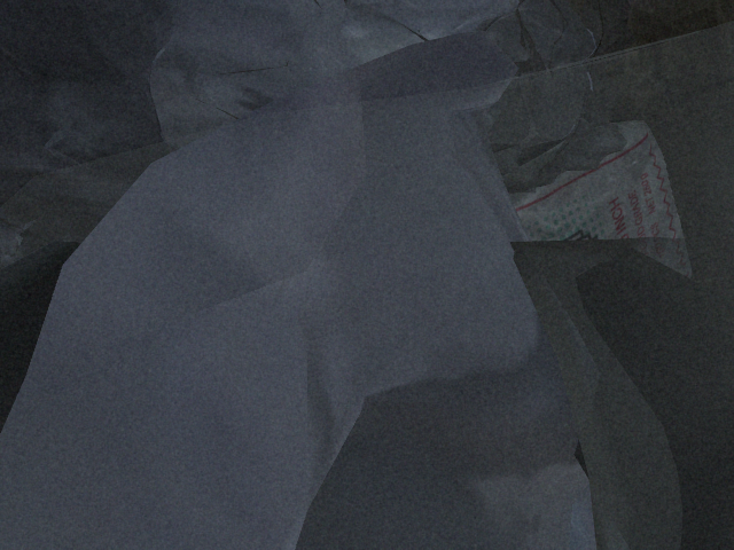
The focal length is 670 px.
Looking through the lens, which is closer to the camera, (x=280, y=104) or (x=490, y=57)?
(x=280, y=104)

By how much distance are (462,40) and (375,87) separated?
0.016 m

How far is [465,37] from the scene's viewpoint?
0.071 metres

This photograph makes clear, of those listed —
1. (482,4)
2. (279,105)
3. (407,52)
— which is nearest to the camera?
(279,105)

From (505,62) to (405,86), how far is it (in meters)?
0.018

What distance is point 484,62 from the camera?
77 millimetres

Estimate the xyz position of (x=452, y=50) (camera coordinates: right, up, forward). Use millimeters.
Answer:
(9, 24, 71)

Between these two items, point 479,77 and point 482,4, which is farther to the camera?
point 482,4

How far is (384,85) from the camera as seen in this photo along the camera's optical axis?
0.207 ft

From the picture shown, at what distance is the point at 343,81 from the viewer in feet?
0.159

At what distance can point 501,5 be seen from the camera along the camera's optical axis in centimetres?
23.2

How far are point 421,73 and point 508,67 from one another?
1.7cm

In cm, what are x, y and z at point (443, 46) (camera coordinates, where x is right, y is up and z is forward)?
(0.8, 2.4, 6.9)

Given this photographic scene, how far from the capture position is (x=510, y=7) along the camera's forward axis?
0.776 feet

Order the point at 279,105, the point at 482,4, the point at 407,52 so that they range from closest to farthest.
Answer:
the point at 279,105
the point at 407,52
the point at 482,4

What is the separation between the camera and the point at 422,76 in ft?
0.233

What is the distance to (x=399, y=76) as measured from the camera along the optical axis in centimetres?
6.4

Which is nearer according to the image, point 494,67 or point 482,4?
point 494,67

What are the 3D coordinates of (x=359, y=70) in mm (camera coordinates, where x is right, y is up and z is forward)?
(-1, 16, 52)

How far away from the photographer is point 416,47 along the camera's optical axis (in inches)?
2.47
